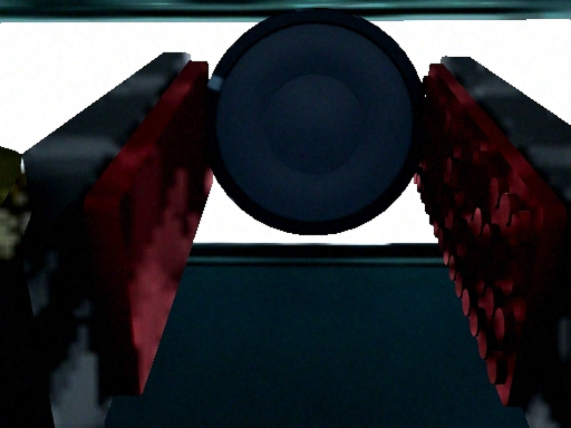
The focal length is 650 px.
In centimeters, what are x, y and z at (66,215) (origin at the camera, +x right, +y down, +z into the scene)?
(-1.7, 0.0, 5.1)

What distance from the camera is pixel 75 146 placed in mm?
64

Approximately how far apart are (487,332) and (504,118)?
24 mm

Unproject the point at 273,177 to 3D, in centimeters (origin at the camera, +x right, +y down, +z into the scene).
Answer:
(-0.2, -0.6, 10.6)

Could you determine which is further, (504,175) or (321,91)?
(321,91)

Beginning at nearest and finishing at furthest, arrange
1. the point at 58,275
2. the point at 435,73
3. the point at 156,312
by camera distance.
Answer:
the point at 58,275, the point at 156,312, the point at 435,73

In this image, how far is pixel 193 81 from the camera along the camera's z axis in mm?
92

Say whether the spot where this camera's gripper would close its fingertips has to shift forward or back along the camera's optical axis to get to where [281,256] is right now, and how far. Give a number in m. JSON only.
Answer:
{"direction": "forward", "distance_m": 0.023}

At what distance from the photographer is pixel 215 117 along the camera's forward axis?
0.342 feet

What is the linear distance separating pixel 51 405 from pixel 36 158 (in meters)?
0.024

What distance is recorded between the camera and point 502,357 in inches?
2.47

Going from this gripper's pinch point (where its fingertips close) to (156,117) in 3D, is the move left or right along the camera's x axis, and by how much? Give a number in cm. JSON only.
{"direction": "left", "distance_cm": 2.0}

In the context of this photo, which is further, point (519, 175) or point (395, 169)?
point (395, 169)

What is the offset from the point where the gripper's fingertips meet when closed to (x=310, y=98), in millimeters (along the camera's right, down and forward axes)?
(-1, -4, -5)

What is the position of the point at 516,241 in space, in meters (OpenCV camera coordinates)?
(0.020, 0.002, 0.057)

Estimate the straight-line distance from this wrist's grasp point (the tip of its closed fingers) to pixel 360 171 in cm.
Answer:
1.1

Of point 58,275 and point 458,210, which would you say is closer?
point 58,275

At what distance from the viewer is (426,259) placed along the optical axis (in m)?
0.130

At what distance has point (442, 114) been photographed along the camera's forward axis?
0.291ft

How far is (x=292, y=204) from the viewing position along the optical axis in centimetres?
10.6

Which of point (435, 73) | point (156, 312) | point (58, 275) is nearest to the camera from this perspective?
point (58, 275)

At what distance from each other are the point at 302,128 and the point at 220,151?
1.4 cm

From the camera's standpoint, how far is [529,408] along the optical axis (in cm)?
6.2

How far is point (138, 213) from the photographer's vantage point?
62 millimetres
